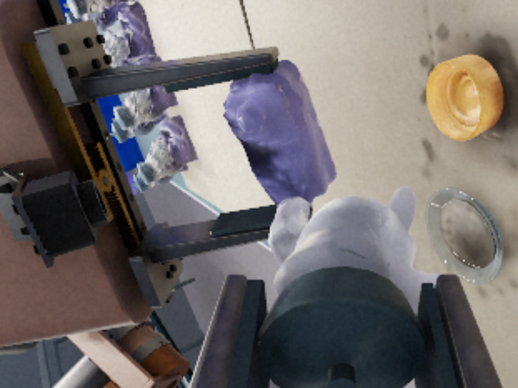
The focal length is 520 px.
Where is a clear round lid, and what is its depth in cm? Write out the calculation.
Location: (463, 217)
Opposite edges: (441, 188), (488, 283)
Span in the image = sqrt((488 - 441)^2 + (283 - 188)^2) = 106 px
Real span: about 5.1 cm
Depth = focal length * real span / span in the image = 520 * 5.1 / 106 = 25.0 cm
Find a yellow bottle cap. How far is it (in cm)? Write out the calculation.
Location: (468, 97)
Opposite edges: (452, 58), (477, 134)
Span in the image = sqrt((477 - 452)^2 + (134 - 58)^2) = 80 px
Real span: about 3.2 cm
Depth = focal length * real span / span in the image = 520 * 3.2 / 80 = 20.8 cm
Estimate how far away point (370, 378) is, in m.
0.088
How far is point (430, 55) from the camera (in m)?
0.232
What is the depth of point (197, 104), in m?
0.569
